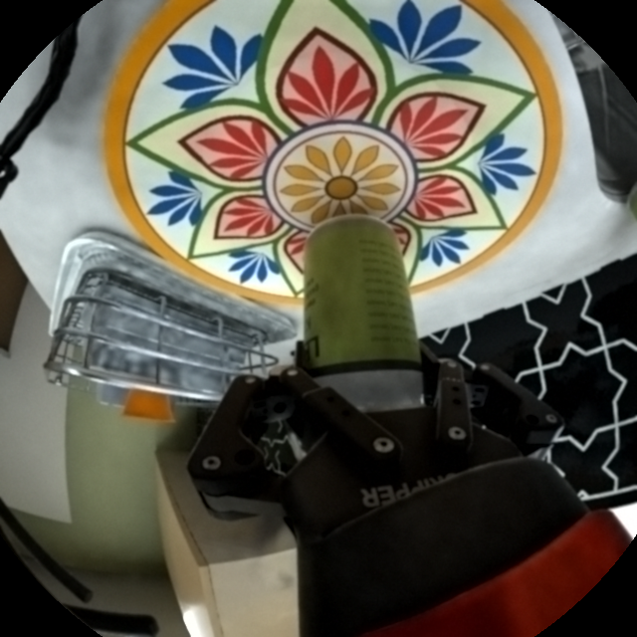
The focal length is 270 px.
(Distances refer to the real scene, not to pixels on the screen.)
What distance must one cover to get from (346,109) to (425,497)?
14.5 centimetres

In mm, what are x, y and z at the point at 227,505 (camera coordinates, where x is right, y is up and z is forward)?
(-28, -57, 64)

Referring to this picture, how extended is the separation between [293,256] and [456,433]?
183 mm

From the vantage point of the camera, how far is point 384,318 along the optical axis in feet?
0.42

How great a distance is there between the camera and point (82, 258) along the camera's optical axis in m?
0.18

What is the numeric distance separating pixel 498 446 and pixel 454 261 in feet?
0.56

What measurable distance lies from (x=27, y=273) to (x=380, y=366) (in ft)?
1.37

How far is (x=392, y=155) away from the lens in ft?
0.41

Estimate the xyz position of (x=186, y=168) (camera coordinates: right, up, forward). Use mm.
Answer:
(-75, 85, 121)

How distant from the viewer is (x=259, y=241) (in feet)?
0.64

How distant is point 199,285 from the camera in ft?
0.78

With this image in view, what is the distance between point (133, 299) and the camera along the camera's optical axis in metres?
0.22

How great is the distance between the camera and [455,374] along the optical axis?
0.364 ft

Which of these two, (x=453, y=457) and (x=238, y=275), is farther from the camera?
(x=238, y=275)

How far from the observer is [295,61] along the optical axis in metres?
0.07

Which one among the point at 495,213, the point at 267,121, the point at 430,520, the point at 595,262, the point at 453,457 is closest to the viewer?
the point at 430,520

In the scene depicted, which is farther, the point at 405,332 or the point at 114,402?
the point at 114,402
